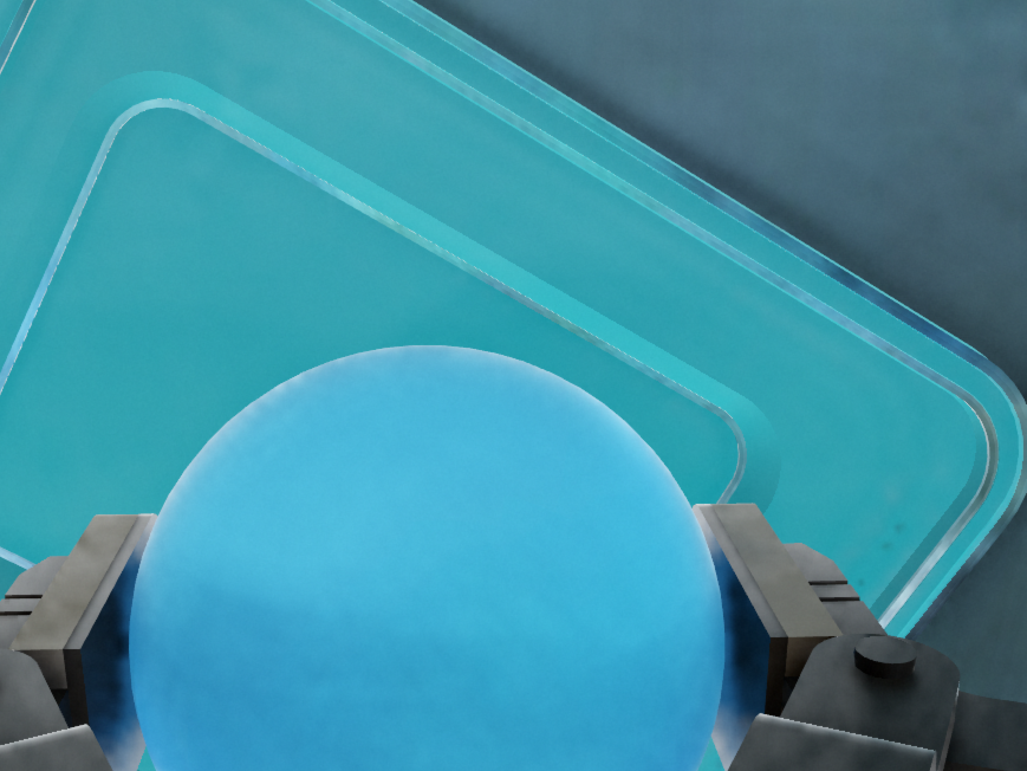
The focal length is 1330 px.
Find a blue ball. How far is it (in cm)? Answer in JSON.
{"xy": [339, 607], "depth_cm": 11.4}
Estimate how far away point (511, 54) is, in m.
0.169
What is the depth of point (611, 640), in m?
0.117
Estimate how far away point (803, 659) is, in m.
0.120
